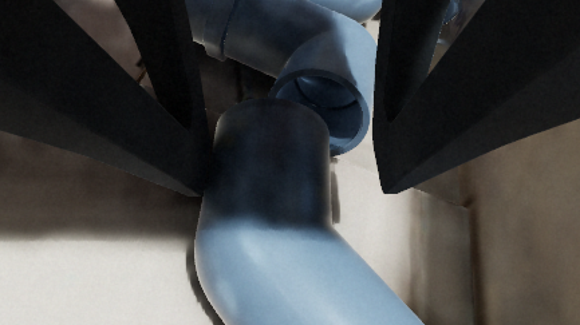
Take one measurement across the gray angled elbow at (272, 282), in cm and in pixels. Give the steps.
Real span ≈ 2.5 cm
Opposite edges: (216, 311), (349, 244)
Span in the image = √((349 − 216)² + (311 − 244)²) = 149 px
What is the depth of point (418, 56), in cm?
6.7
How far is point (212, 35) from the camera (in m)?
0.12
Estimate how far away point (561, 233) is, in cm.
7.3
